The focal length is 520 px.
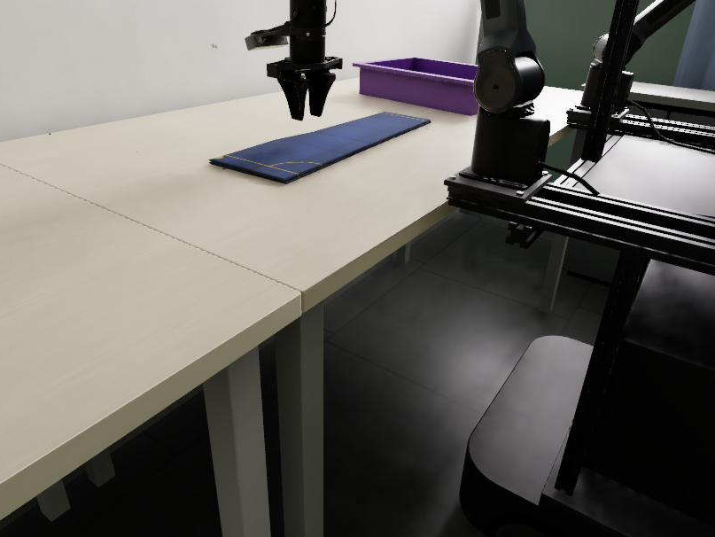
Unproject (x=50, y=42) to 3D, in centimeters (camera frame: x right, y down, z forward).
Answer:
(-52.0, -38.4, 89.0)

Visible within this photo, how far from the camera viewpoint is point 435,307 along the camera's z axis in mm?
1850

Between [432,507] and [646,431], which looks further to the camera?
[432,507]

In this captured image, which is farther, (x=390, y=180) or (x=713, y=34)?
(x=713, y=34)

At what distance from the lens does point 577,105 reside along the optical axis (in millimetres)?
1131

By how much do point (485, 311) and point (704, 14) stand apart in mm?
1249

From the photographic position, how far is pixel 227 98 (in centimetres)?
122.8

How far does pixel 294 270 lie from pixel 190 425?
976mm

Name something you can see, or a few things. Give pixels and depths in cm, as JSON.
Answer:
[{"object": "tub", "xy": [427, 78], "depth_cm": 120.1}, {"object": "denim trousers", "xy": [354, 135], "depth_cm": 96.0}]

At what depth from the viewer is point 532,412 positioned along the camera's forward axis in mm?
1137

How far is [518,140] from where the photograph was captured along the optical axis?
2.118 feet

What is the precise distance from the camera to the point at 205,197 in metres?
0.693

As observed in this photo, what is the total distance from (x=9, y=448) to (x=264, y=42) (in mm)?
691

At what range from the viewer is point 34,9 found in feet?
2.800

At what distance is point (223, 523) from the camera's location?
618mm

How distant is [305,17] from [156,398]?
61.8 cm

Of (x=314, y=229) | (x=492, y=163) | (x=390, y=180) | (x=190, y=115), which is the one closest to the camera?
(x=314, y=229)

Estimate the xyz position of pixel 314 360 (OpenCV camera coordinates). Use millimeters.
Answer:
(-49, 104, 606)
